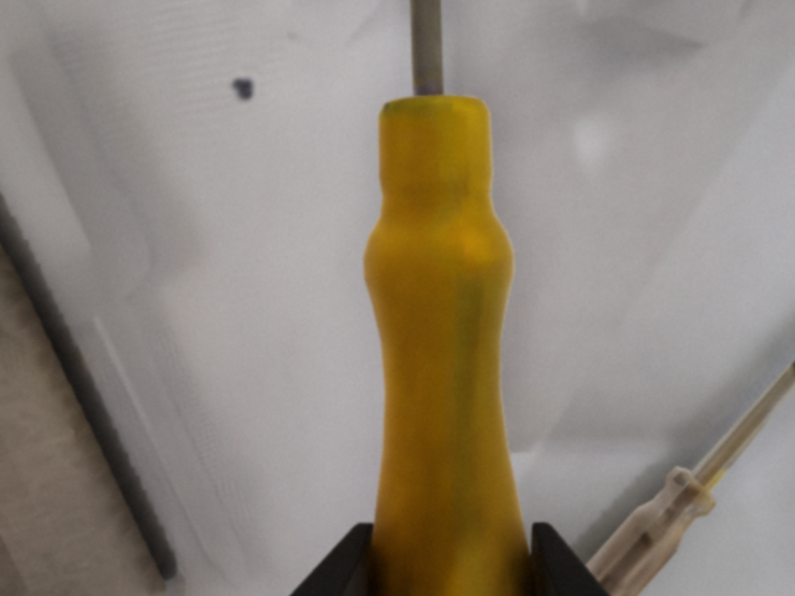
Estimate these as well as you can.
Distance from the end of the fingers to the clear voltage tester, please.
Answer: Around 49 mm
